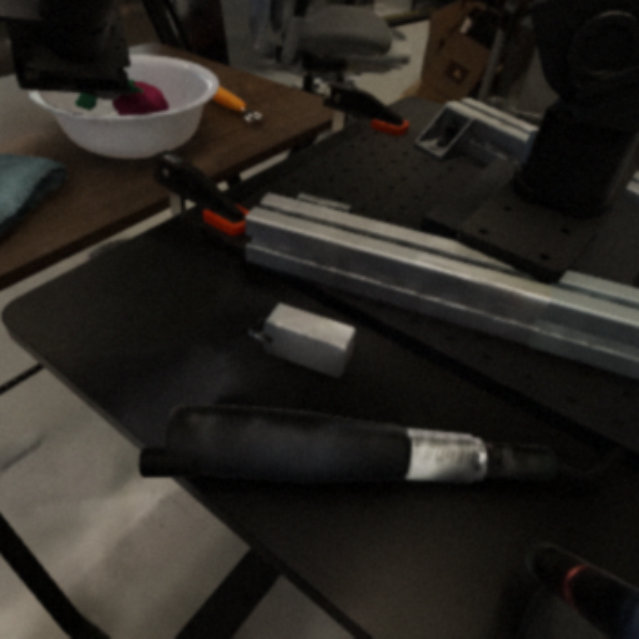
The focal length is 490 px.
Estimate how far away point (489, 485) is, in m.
0.26
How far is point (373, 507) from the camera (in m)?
0.25
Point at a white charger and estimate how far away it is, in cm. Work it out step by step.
Pixel: (307, 340)
Edge pixels: (293, 362), (310, 312)
Size in the image = sqrt((310 - 293)**2 + (362 - 312)**2) = 53 px
Actual size ~ 3.4 cm
Depth = focal length * actual size / size in the image = 490 * 3.4 / 53 = 31.4 cm
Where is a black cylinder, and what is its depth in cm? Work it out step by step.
Pixel: (289, 449)
Edge pixels: (165, 440), (553, 454)
Size in the image = sqrt((553 - 165)**2 + (454 - 440)**2) = 388 px
Actual size ~ 19.1 cm
Depth = focal length * actual size / size in the image = 490 * 19.1 / 388 = 24.1 cm
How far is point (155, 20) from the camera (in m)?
0.90
